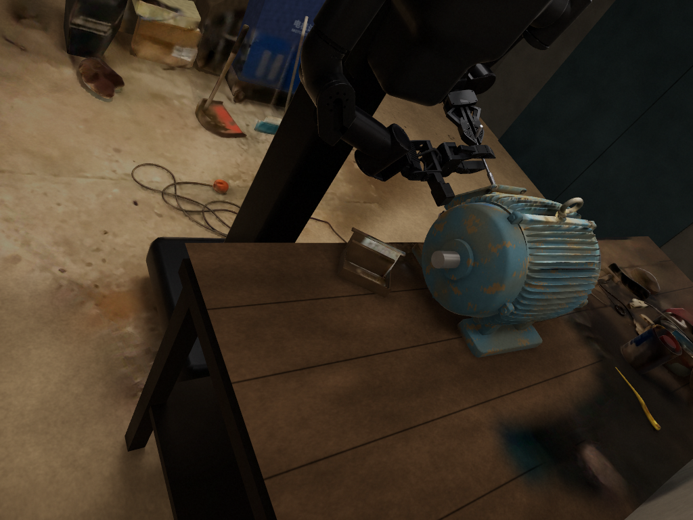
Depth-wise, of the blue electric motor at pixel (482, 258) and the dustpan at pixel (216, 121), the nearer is the blue electric motor.
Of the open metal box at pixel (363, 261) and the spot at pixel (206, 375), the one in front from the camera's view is the open metal box at pixel (363, 261).
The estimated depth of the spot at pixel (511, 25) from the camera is ninety-five centimetres.
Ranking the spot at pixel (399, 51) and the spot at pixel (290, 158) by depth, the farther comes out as the spot at pixel (290, 158).
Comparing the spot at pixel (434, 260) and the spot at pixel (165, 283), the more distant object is the spot at pixel (165, 283).
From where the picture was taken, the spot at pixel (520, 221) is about one hundred two centimetres away.
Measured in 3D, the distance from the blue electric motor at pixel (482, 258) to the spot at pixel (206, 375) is ninety-four centimetres.
